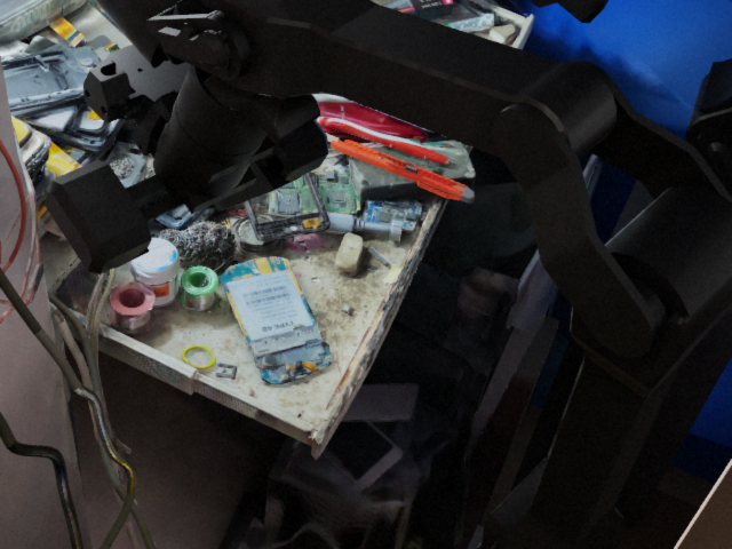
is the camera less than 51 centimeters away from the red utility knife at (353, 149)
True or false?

false

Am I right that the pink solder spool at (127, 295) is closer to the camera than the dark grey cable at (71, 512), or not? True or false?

false

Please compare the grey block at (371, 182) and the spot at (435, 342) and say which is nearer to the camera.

grey block at (371, 182)

